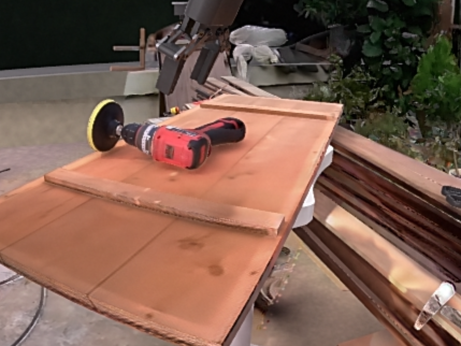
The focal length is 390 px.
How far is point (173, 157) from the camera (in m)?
0.593
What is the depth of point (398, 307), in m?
0.494
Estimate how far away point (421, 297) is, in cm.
47.4
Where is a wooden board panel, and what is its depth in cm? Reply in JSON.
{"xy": [209, 257], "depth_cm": 37.1}
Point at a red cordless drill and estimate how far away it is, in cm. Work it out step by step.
Position in the image: (102, 121)
Edges: (88, 125), (221, 145)
Apparent span = sqrt((221 - 88)^2 + (145 - 125)^2) = 134 px
Actual span: about 23.0 cm
Depth = focal length * actual span / apparent span = 390 * 23.0 / 134 = 66.9 cm
